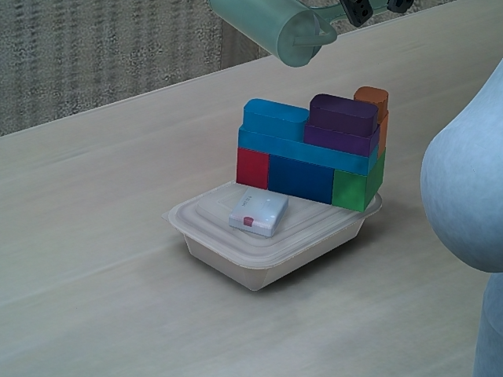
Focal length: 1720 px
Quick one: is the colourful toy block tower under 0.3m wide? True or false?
true
